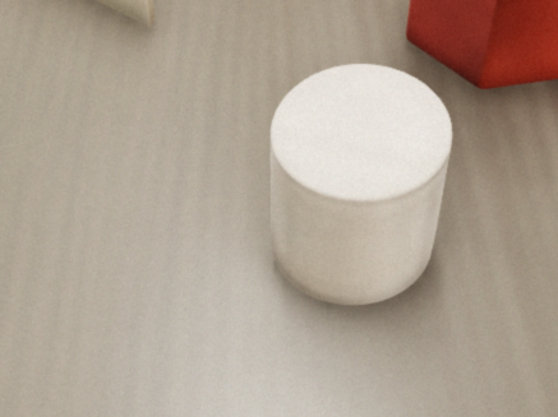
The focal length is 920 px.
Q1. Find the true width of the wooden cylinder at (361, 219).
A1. The real width of the wooden cylinder at (361, 219) is roughly 2.7 centimetres.

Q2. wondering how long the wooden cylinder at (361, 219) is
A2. Measured along its longest side, the wooden cylinder at (361, 219) is about 4.1 centimetres.

